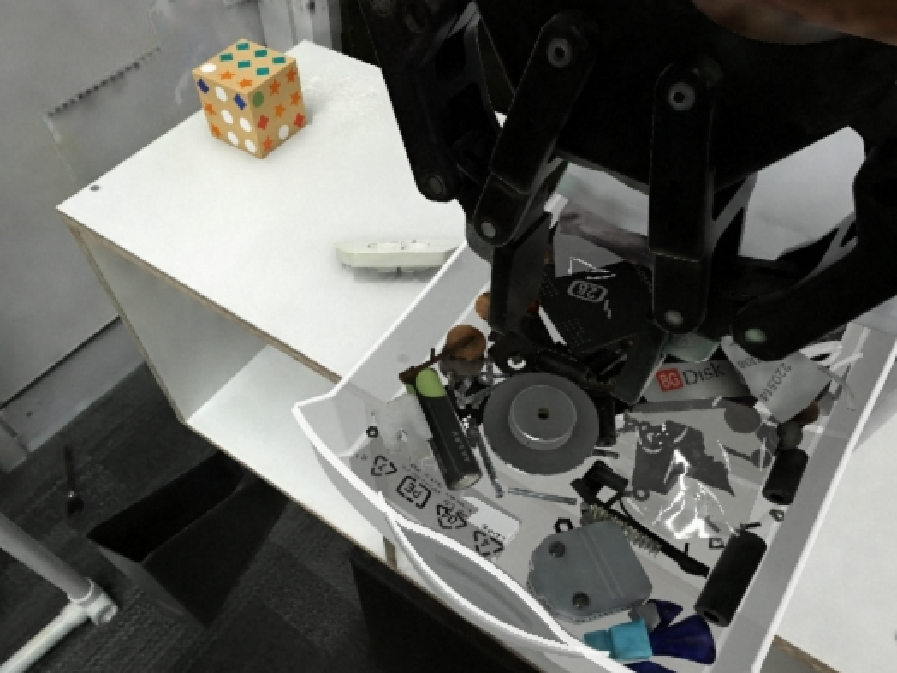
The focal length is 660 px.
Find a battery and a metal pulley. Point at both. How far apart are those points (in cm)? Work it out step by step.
Battery: pixel (454, 442), depth ≈ 24.4 cm
Metal pulley: pixel (545, 440), depth ≈ 24.2 cm
Difference in the image plane ≈ 3.3 cm
Depth difference = 24.4 − 24.2 = 0.2 cm
Total distance = √(difference in the image plane² + depth difference²) = √(3.3² + 0.2²) = 3.3 cm
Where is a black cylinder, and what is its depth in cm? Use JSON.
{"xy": [707, 605], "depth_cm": 21.3}
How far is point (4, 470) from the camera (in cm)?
127.5
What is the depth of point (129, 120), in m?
1.268
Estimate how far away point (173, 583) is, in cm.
96.1
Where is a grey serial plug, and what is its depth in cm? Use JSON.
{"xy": [594, 581], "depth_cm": 21.6}
